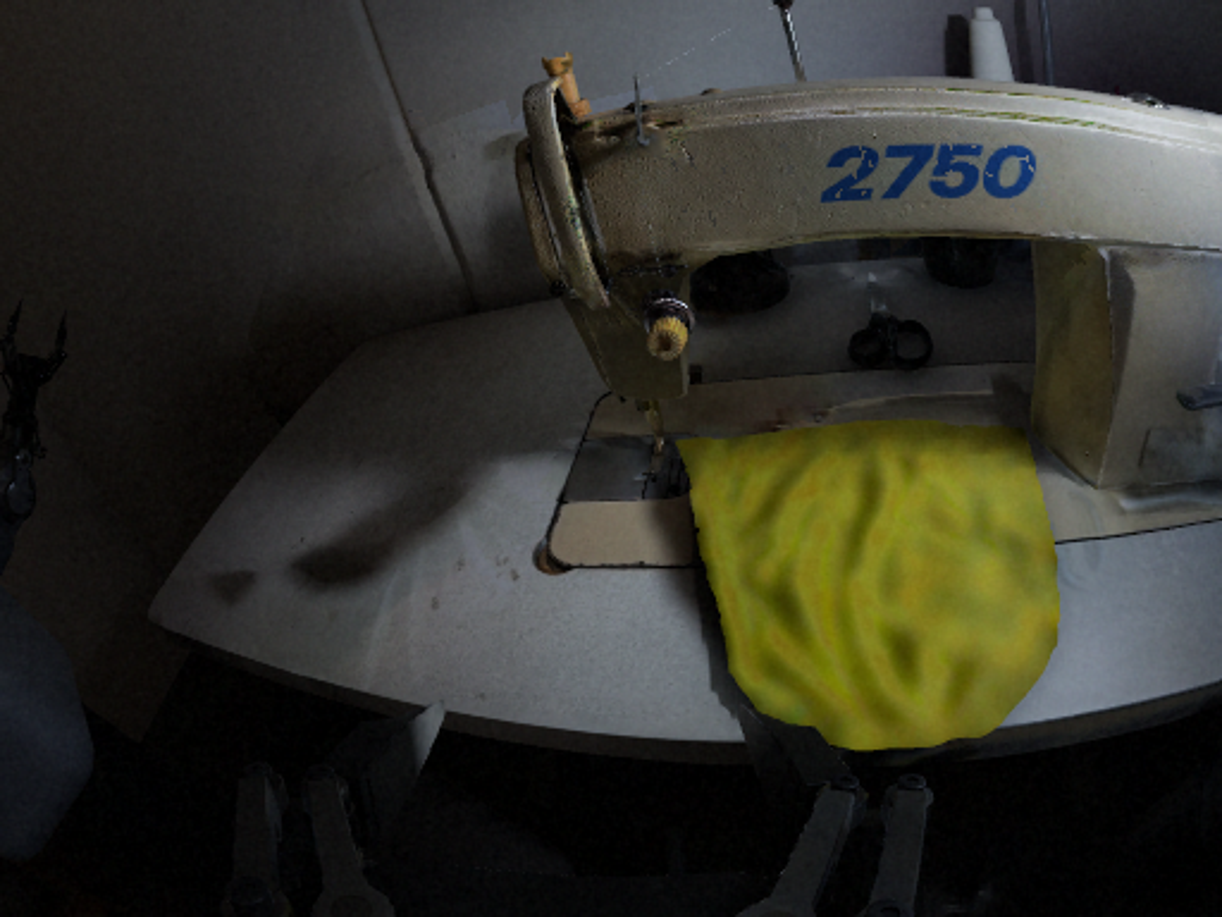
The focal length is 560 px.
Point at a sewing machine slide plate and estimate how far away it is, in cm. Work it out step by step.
Pixel: (624, 483)
Endpoints: (570, 471), (646, 468)
Apparent size = √((646 − 570)² + (471 − 468)²) = 76 px
Real size ≈ 5.6 cm
Distance from the camera = focal length × real size / apparent size = 560 × 5.6 / 76 = 41.3 cm
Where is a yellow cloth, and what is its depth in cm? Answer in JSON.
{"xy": [929, 555], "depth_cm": 26.2}
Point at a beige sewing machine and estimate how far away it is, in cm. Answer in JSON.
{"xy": [1127, 431], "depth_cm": 22.6}
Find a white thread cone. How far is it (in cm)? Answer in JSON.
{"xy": [986, 39], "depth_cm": 33.6}
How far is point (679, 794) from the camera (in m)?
0.88
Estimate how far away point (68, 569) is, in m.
1.06
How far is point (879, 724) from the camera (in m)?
0.20
